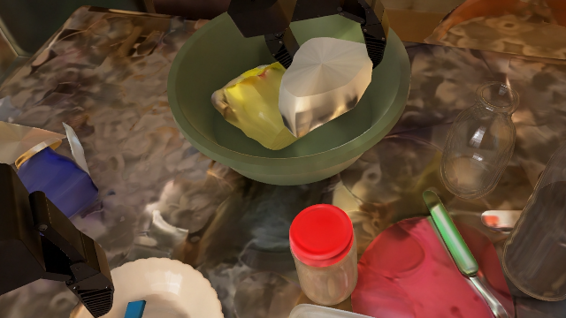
Question: Estimate, in the real 3D scene, the distance from the red capped jar at <330, 288> to the small glass jar at <476, 139>.
Answer: Best guess: 0.210 m.

Question: which one closer to camera, pixel <45, 208> or pixel <509, 214>?
Answer: Pixel <45, 208>, it seems.

Question: Estimate the true distance between pixel <45, 208> and the green handled utensil at <456, 248>.
Answer: Around 0.409 m, point to point.

Question: Checking: how far is pixel <156, 0> from pixel <275, 108>?
Answer: Somewhere around 0.430 m.

Question: Work out how far the green handled utensil at <456, 248> is from the camera's viewpoint.
Answer: Close to 0.533 m.

Question: Quick one: depth of the small glass jar at <476, 139>?
Answer: Estimated at 0.511 m.

